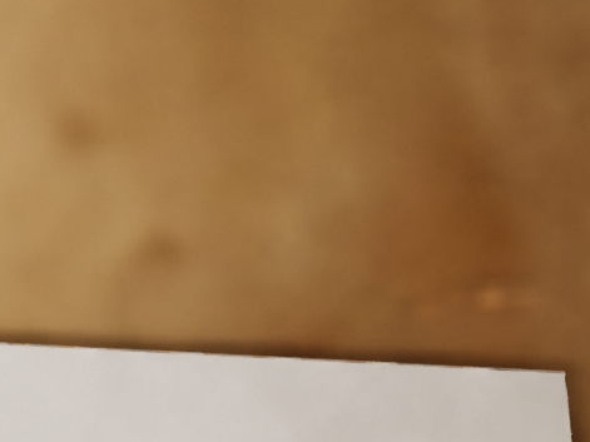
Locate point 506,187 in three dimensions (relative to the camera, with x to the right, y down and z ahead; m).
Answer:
(0.032, -0.005, 0.183)

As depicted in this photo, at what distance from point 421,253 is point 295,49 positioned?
37 mm

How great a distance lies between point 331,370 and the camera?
0.598ft

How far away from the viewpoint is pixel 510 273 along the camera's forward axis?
0.186m

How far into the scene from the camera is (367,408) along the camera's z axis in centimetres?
18.4

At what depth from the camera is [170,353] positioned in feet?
0.589

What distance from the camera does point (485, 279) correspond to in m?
0.186

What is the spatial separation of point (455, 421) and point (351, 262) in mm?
30

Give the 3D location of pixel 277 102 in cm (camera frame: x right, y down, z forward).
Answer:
(-0.3, -1.8, 17.7)

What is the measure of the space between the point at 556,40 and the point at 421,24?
0.021 meters

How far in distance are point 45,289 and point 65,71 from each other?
1.34 inches

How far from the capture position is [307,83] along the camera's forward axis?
17.7 cm

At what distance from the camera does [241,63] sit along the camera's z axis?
0.176 metres

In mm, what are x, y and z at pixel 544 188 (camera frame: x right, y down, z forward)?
(38, -5, 184)

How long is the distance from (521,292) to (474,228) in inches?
0.51

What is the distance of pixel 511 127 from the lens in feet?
0.595

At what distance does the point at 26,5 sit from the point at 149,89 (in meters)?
0.022

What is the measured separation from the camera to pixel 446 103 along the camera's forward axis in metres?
0.180
